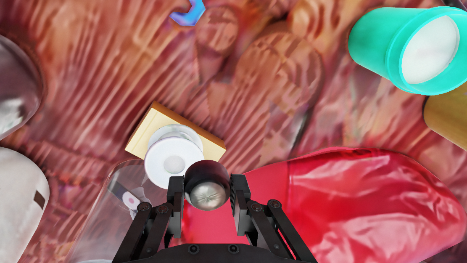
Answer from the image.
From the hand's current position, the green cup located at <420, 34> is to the right.
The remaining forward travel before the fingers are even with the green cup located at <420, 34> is 67 mm.
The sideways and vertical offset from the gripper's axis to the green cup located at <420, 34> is 163 mm to the right and 81 mm up.
